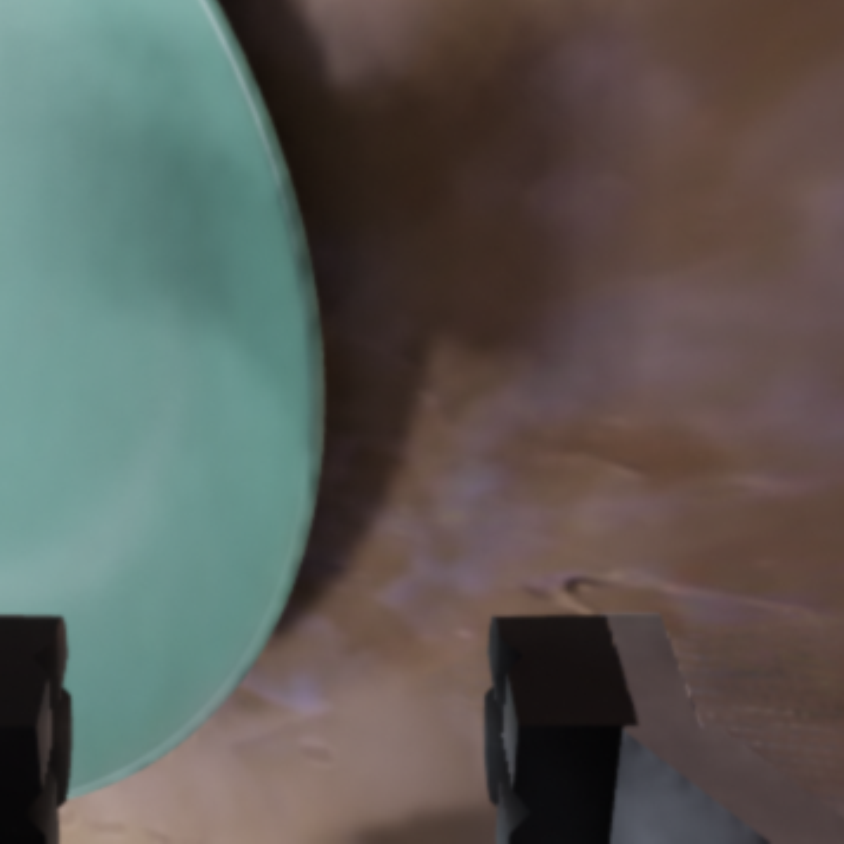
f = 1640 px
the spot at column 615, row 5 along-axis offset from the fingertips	0.047 metres
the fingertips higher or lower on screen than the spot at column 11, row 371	lower
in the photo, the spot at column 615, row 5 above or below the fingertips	above
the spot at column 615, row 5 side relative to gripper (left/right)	right
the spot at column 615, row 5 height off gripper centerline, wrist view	up: 0.048 metres
